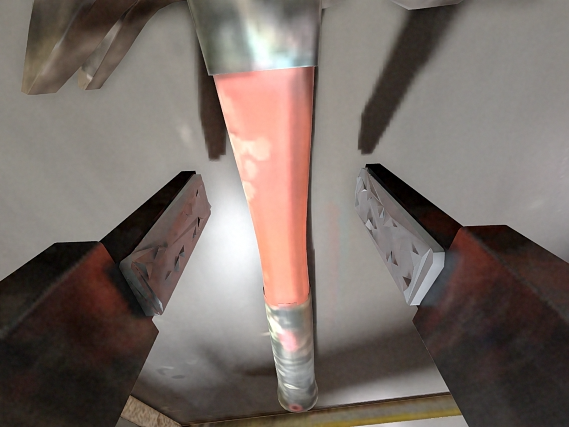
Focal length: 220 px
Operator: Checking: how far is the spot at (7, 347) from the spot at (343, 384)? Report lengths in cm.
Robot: 25 cm
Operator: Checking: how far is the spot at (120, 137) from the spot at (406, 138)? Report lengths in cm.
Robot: 11 cm
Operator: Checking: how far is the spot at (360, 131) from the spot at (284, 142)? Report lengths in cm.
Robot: 3 cm
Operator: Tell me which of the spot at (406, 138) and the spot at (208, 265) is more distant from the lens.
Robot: the spot at (208, 265)
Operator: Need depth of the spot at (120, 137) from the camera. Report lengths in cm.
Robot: 8 cm
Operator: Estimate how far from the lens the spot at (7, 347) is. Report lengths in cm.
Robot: 2 cm
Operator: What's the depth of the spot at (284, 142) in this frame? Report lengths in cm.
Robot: 6 cm
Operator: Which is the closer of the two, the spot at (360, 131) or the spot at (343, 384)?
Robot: the spot at (360, 131)
